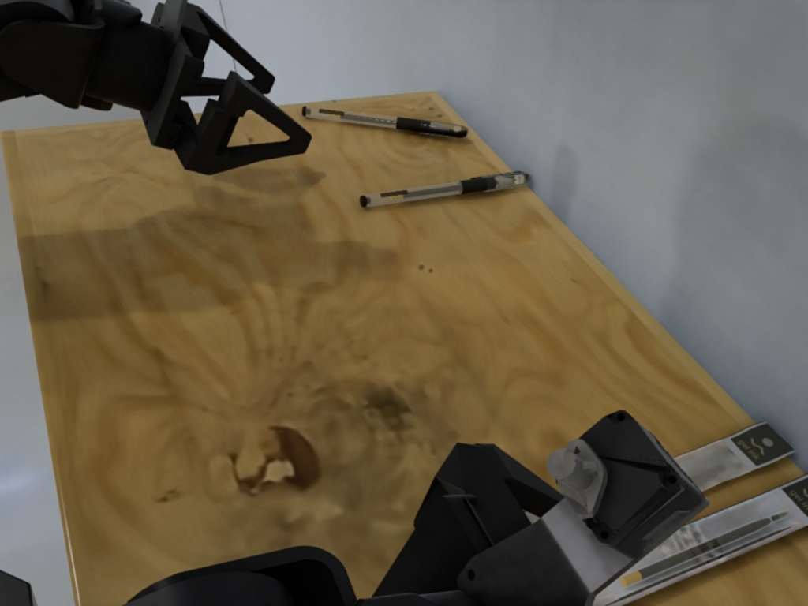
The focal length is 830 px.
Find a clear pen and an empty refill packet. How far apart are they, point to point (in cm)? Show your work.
Clear pen: at (364, 118), depth ≈ 73.8 cm
Empty refill packet: at (753, 438), depth ≈ 49.2 cm
Gap in the image plane ≈ 34.2 cm
Depth gap = 73.8 - 49.2 = 24.6 cm
Total distance = √(gap in the image plane² + depth gap²) = √(34.2² + 24.6²) = 42.1 cm
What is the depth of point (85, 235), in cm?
58.1
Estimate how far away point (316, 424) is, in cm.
47.1
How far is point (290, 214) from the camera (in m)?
0.627
